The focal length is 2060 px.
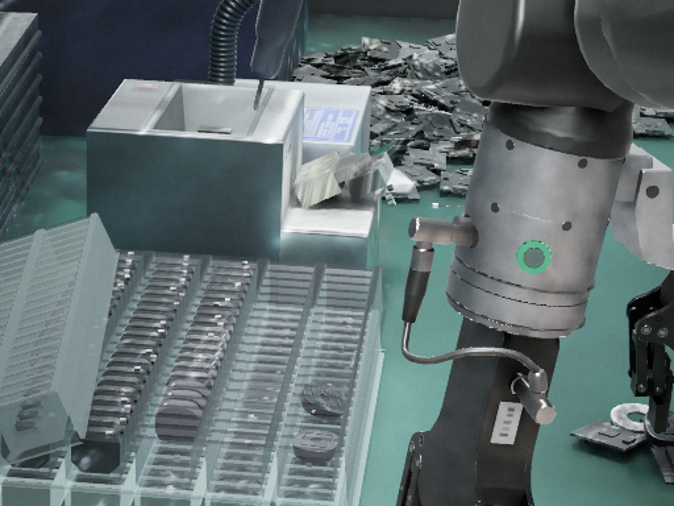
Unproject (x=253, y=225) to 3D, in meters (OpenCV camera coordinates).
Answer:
(-0.056, -0.018, 1.373)

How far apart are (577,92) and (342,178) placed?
64.2 centimetres

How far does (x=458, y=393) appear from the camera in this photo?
0.84m

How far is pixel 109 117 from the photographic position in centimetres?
138.4

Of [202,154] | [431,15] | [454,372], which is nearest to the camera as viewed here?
[454,372]

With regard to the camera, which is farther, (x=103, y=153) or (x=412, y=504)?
(x=103, y=153)

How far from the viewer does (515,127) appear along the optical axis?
30.89 inches

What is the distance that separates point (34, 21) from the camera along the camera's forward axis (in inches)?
65.95

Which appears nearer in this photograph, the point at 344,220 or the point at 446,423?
the point at 446,423

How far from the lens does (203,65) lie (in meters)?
1.79

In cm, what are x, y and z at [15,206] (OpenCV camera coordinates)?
(-25.3, -3.7, 161.6)

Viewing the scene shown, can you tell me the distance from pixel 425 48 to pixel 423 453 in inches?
49.27

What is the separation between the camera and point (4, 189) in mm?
1571

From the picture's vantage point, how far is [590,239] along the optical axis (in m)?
0.80

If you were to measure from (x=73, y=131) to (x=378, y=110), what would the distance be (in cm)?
27.6

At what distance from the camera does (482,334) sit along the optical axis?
2.718ft

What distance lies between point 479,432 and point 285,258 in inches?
22.39
